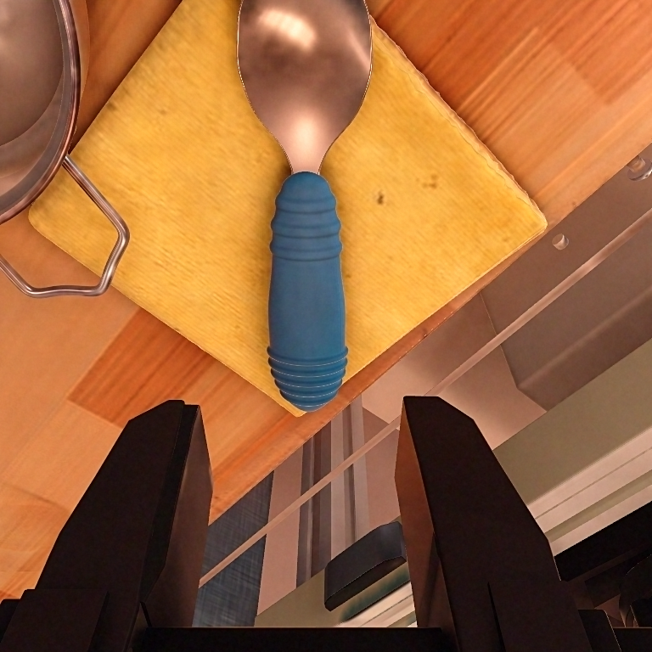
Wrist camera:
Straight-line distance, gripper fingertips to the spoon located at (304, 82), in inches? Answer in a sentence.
Measured at the fingertips, my distance to the spoon located at (304, 82) is 3.4 inches.

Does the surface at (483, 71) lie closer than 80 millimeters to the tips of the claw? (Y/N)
N.

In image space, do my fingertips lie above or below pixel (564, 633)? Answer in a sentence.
In the frame, the fingertips are above pixel (564, 633).

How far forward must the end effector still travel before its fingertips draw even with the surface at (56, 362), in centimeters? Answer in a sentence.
In the pointing direction, the distance still to close between the jaws and the surface at (56, 362) is 8.1 centimeters.

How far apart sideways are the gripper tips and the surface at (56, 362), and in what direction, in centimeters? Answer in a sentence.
The arm's lateral step to align the jaws with the surface at (56, 362) is 8.8 centimeters to the left.

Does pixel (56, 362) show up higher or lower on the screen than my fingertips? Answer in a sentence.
In the shot, pixel (56, 362) appears higher than the fingertips.

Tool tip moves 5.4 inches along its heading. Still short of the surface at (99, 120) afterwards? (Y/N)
N.

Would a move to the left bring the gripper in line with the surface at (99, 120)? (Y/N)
Y.

